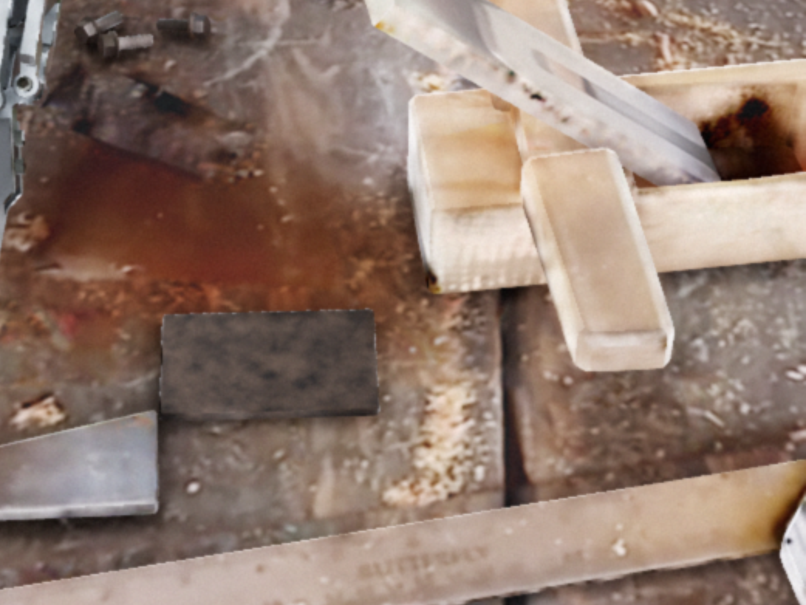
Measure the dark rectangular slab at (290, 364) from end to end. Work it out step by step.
Actual span ≈ 8.2 cm
Edges: (161, 368), (377, 362)
Span in the image = √((377 − 161)² + (368 − 362)²) = 216 px
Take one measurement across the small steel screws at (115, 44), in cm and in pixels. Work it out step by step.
Actual span ≈ 2.0 cm
Edges: (97, 42), (142, 47)
Span in the image = √((142 − 97)² + (47 − 42)²) = 45 px
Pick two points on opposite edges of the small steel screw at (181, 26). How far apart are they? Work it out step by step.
Actual span ≈ 2.5 cm
Edges: (156, 26), (210, 26)
Span in the image = 210 − 156 = 54 px
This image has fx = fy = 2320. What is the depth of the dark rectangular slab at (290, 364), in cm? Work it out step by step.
Depth = focal length × actual span / span in the image = 2320 × 8.2 / 216 = 88.1 cm
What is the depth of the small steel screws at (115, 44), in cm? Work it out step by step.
Depth = focal length × actual span / span in the image = 2320 × 2.0 / 45 = 103.1 cm
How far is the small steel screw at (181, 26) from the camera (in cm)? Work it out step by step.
Depth = focal length × actual span / span in the image = 2320 × 2.5 / 54 = 107.4 cm
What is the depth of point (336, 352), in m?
0.886
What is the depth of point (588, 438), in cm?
86.1
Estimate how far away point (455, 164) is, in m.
0.900
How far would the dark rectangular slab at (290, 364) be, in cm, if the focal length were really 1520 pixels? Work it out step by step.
Depth = focal length × actual span / span in the image = 1520 × 8.2 / 216 = 57.7 cm
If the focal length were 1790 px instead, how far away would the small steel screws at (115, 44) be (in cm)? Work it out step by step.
Depth = focal length × actual span / span in the image = 1790 × 2.0 / 45 = 79.6 cm
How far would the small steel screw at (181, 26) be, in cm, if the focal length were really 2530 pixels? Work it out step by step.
Depth = focal length × actual span / span in the image = 2530 × 2.5 / 54 = 117.1 cm
